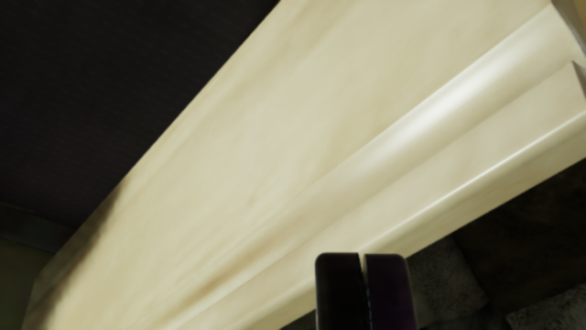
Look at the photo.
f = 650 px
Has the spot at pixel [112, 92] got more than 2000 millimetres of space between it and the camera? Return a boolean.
false
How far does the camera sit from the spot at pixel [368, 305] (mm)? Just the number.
96
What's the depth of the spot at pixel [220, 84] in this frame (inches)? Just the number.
17.0
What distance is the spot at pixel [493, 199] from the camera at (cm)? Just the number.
21.0
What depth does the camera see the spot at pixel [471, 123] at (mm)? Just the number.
228
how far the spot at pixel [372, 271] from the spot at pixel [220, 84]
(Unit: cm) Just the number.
34.5
